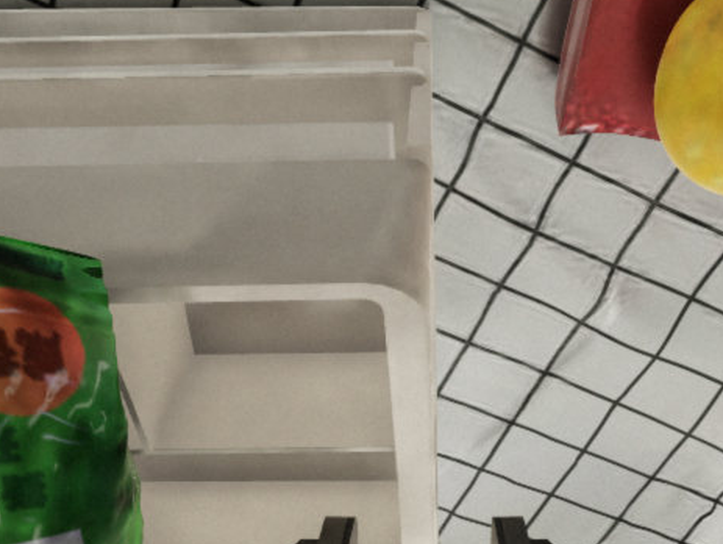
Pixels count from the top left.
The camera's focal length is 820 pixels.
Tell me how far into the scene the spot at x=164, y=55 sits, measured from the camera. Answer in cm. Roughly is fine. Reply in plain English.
Its depth is about 31 centimetres.
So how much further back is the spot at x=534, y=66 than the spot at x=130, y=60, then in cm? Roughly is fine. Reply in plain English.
5 centimetres.
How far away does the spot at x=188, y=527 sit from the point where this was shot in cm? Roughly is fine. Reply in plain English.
About 23 centimetres from the camera.
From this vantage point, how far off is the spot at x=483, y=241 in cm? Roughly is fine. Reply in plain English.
41 centimetres, roughly.
